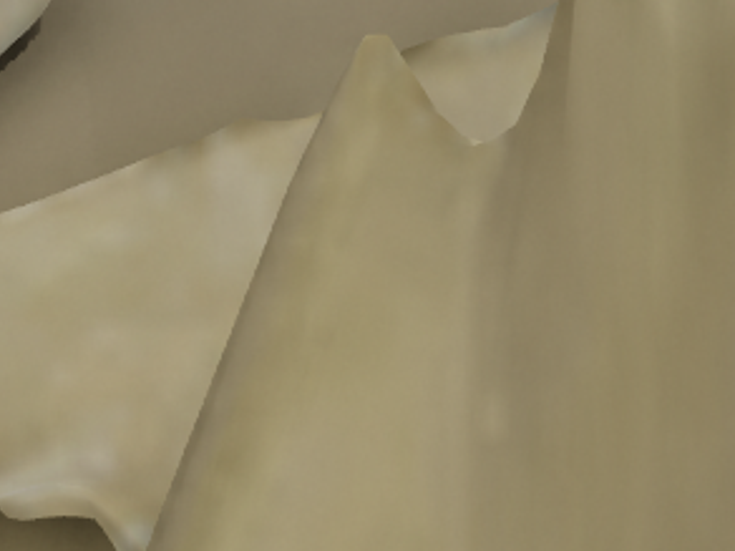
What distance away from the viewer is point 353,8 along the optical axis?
279 millimetres

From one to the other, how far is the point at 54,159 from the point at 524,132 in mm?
148

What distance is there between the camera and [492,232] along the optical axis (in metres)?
0.112

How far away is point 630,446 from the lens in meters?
0.096

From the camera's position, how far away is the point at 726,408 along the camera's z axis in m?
0.094

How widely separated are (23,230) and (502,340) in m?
0.143

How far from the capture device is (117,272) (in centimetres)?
23.3

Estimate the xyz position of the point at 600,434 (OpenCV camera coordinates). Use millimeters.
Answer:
(10, 7, 98)

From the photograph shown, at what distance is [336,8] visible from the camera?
0.279 m

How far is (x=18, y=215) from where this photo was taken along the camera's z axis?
9.62 inches

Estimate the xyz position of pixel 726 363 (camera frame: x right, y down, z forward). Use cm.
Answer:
(1.5, 0.4, 9.5)

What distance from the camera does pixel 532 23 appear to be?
0.245 meters

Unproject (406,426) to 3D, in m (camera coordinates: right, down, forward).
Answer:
(0.002, 0.007, 0.106)

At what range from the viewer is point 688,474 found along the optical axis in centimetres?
9.4
